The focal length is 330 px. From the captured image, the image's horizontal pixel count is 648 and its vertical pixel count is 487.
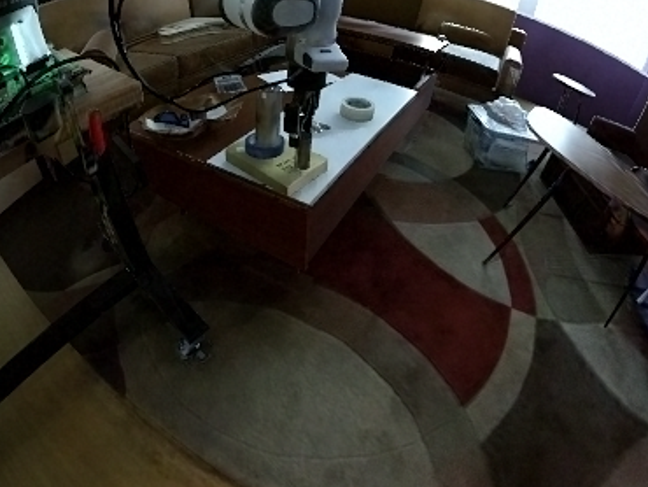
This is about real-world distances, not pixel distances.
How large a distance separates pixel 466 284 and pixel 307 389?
2.104 ft

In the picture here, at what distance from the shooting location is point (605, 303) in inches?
39.78

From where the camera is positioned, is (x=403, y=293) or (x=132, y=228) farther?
(x=403, y=293)

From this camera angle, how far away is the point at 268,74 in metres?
1.21

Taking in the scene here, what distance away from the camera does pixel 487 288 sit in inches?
41.71

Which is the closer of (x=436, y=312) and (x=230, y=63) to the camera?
(x=436, y=312)

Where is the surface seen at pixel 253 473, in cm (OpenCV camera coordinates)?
(-17.9, 53.9, 64.3)

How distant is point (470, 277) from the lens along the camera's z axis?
3.574 feet

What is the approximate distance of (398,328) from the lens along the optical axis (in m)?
0.94

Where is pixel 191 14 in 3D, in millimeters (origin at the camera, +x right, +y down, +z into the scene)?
(-956, -1536, 1787)

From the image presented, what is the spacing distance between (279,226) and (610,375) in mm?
1208

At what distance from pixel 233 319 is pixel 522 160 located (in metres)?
1.65

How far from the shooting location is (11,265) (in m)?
0.94

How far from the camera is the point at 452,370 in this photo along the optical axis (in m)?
0.85

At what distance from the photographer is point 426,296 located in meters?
1.03

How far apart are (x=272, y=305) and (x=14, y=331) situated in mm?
957

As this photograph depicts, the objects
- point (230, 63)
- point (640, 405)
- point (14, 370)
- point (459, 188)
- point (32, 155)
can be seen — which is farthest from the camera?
point (230, 63)

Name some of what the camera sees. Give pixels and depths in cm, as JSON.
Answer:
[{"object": "white tape roll", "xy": [359, 112], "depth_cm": 93.5}, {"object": "book", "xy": [288, 184], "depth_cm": 67.3}, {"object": "silver can", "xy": [268, 100], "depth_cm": 63.6}]
